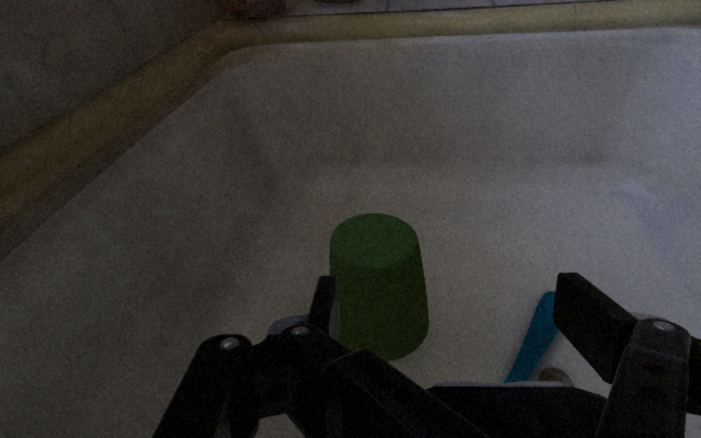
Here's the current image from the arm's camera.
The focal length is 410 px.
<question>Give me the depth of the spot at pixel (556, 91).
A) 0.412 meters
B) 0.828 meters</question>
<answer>A</answer>
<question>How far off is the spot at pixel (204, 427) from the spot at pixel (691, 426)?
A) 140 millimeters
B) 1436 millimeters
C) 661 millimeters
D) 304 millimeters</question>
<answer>D</answer>
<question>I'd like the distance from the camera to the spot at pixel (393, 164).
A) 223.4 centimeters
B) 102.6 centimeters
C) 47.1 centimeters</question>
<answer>C</answer>
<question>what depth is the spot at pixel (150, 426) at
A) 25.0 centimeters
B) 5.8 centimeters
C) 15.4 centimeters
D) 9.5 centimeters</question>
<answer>A</answer>
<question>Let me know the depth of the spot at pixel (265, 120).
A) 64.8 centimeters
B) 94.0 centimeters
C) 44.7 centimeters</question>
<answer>C</answer>
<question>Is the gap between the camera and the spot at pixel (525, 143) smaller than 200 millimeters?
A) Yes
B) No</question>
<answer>B</answer>
